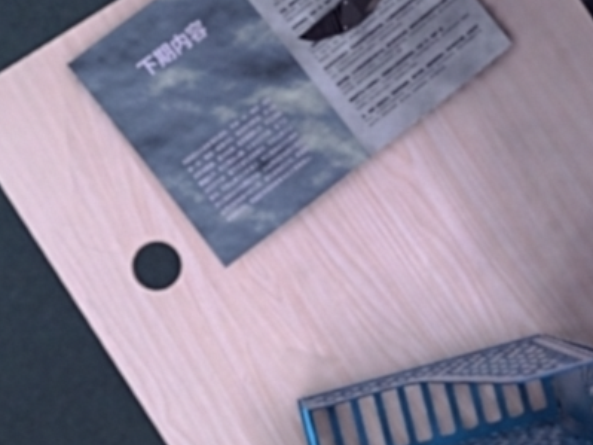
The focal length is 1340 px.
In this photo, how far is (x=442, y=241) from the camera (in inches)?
53.86

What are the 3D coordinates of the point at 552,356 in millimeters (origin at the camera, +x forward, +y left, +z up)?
(1195, -228, -120)

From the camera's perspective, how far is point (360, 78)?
4.470ft

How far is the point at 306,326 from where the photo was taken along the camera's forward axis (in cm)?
136.6

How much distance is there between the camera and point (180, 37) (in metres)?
1.36

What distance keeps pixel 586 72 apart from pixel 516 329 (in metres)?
0.28

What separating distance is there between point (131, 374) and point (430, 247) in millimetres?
325

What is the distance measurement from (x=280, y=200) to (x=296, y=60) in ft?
0.47

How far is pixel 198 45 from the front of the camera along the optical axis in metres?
1.36

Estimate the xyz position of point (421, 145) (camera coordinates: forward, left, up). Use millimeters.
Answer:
(1370, -128, 79)

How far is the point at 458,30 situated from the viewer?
1357 millimetres

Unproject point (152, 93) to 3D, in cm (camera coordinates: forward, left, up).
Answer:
(136.0, 14.5, 13.0)

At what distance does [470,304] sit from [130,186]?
0.36 m

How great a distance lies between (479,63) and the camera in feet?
4.45

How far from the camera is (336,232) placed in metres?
1.37

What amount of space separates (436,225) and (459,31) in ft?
0.65

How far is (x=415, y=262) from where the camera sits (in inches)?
53.84

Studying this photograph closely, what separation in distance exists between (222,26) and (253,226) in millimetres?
206
